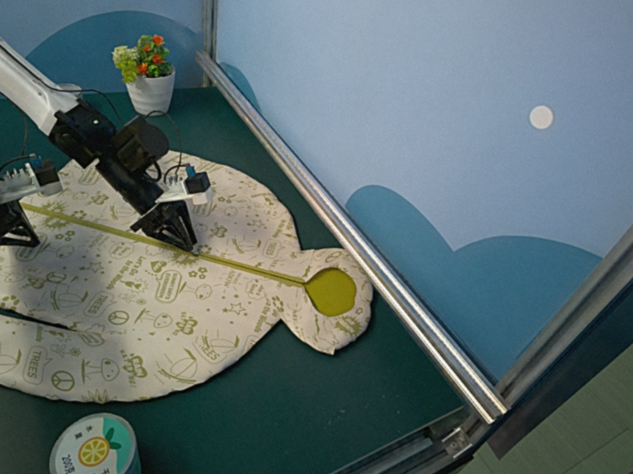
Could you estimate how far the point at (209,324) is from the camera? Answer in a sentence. I'd estimate 66.6 cm.
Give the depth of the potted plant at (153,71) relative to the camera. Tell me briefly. Around 106.2 cm.
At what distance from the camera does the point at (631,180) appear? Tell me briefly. Roughly 43.4 cm from the viewpoint.
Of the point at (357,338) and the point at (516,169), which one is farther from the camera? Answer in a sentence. I think the point at (357,338).
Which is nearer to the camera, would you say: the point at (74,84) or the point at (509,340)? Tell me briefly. Should be the point at (509,340).
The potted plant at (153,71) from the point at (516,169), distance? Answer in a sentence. That's roughly 90.2 cm.
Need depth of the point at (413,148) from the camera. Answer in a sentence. That's 67.2 cm.
